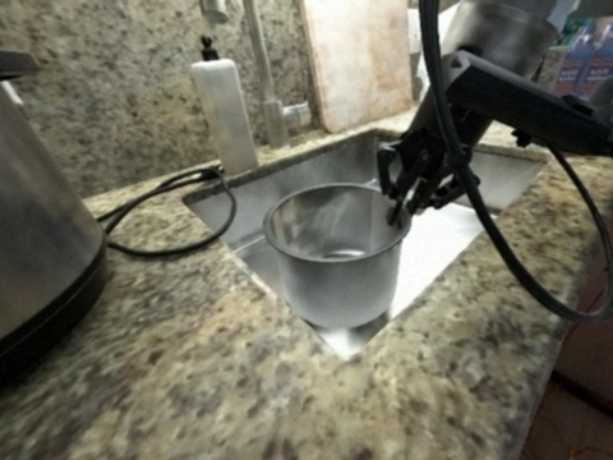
what's the real distance the black power cord at (x=128, y=207) to the wooden cutting board at (x=363, y=56)
Use a full sentence.
From the black power cord at (x=128, y=207) to the wooden cutting board at (x=363, y=56) it is 646 millimeters.
How distant is pixel (x=1, y=262) from the white soap bottle at (x=226, y=134)? Use a full sentence.
The 3D distance between the white soap bottle at (x=226, y=134) and pixel (x=1, y=262) comes to 340 millimeters.
What distance separates the white soap bottle at (x=226, y=134) from the camera? Use a full sentence.
From the lens, the white soap bottle at (x=226, y=134) is about 452 millimeters away.
Who is nearer to the camera, pixel (x=556, y=33) or the wooden cutting board at (x=363, y=56)? Use a full sentence.
Of pixel (x=556, y=33) and the wooden cutting board at (x=363, y=56), the camera is closer to pixel (x=556, y=33).
If I'm looking through this camera, how far away is the faucet lever handle at (x=304, y=109)? Use a full sentence.
Measured from the camera, the faucet lever handle at (x=304, y=109) is 586 millimeters away.
